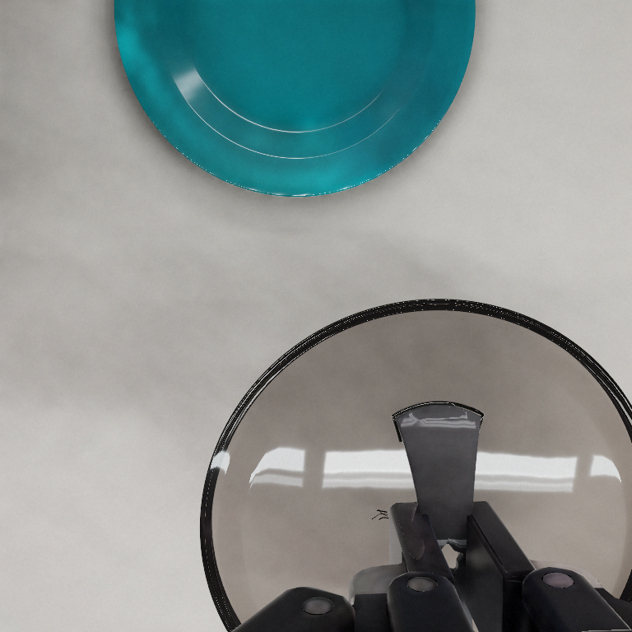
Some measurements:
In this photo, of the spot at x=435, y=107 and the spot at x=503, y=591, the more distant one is the spot at x=435, y=107.
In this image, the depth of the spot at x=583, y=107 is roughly 0.21 m.
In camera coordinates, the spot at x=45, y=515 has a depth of 0.23 m.
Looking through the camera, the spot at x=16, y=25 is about 0.21 m away.
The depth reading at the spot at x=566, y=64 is 0.21 m.
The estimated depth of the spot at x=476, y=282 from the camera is 0.22 m.
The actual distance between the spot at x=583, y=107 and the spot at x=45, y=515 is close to 0.21 m.
